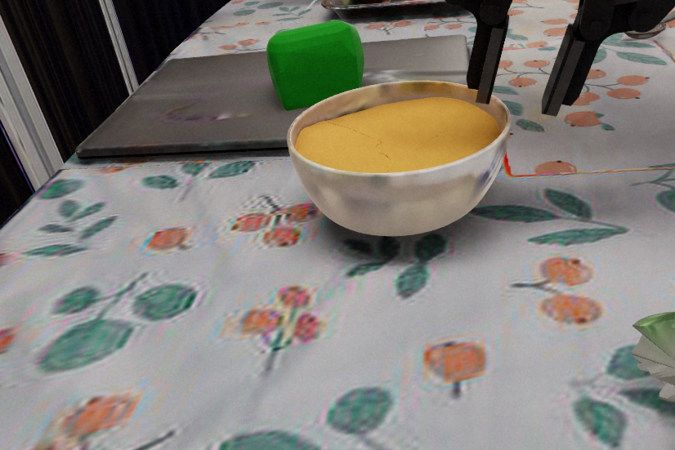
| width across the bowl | 106 mm |
